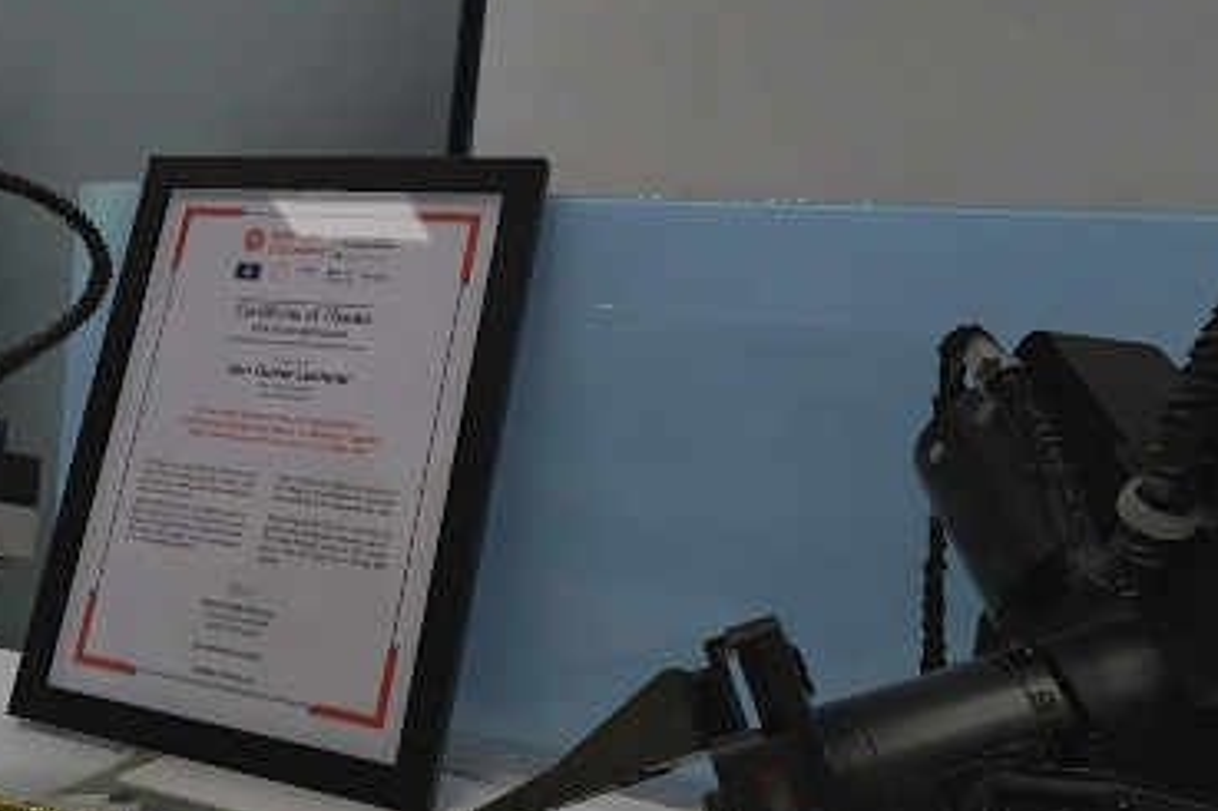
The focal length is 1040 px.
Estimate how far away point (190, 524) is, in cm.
55.8
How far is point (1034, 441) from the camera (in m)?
0.254
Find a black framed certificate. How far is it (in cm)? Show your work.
Location: (299, 342)
Opposite edges: (218, 767), (371, 155)
Apparent size = sqrt((371 - 218)**2 + (767 - 155)**2) = 631 px
Real size ~ 33.2 cm
Distance from the camera = focal length * real size / apparent size = 1040 * 33.2 / 631 = 54.7 cm
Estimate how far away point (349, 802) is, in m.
0.491
